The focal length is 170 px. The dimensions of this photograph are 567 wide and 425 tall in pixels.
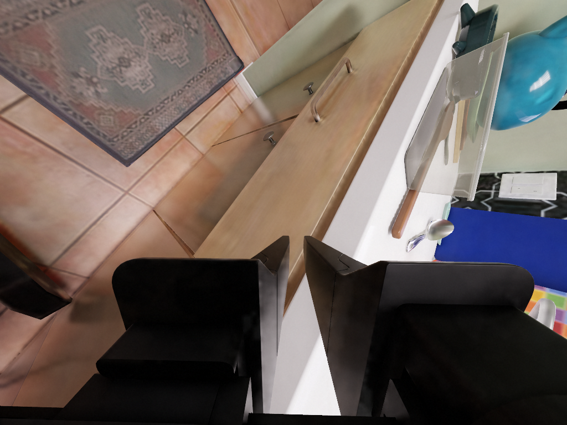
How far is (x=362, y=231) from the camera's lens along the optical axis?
0.149 m

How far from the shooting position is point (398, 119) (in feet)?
0.676

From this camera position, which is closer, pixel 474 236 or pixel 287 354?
pixel 287 354

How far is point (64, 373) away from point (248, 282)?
1.864 feet

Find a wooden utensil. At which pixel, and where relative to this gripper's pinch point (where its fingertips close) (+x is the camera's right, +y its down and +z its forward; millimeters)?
[410, 199], offset (139, -35, 92)

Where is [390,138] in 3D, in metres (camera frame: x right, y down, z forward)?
(0.123, -0.085, 0.196)

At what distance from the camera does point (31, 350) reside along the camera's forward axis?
1.701 feet

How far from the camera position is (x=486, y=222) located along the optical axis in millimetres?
556

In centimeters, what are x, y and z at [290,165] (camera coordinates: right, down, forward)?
(1.3, -7.8, 28.7)

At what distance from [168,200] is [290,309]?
2.438ft

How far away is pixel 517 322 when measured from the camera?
3.0cm

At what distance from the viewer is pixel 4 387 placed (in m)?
0.458

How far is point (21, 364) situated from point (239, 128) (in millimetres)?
1011

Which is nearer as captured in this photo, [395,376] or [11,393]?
[395,376]

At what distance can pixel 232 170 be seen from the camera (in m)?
0.476

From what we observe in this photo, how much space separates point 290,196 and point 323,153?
0.282 ft

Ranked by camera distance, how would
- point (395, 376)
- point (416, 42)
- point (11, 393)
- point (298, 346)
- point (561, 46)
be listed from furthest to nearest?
point (11, 393) → point (561, 46) → point (416, 42) → point (298, 346) → point (395, 376)

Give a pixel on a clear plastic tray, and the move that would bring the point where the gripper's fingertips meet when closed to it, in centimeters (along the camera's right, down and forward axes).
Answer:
[459,150], offset (14.7, -7.5, 4.4)

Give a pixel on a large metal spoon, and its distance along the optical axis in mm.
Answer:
[438, 230], 388 mm

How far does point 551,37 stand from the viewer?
342mm
